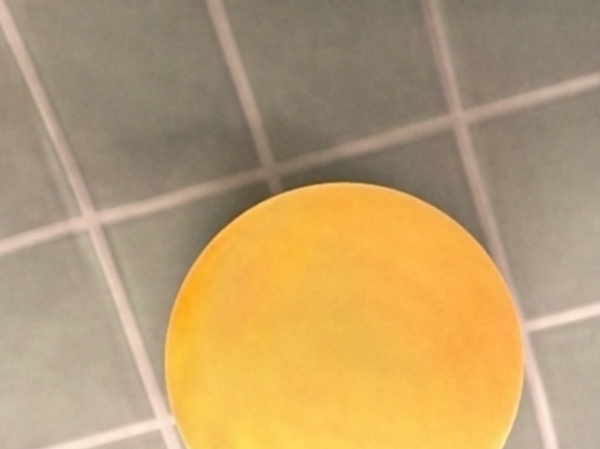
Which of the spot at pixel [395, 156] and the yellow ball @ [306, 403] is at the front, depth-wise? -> The yellow ball @ [306, 403].
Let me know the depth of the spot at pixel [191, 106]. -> 9.6 inches.
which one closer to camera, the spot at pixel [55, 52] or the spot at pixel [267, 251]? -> The spot at pixel [267, 251].
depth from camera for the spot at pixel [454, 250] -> 8.2 inches.
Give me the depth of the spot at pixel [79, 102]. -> 9.6 inches.
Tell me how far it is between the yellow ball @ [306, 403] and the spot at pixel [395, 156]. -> 2.7 inches.
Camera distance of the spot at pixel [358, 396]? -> 7.7 inches.
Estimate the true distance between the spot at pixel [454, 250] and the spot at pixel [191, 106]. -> 2.5 inches.
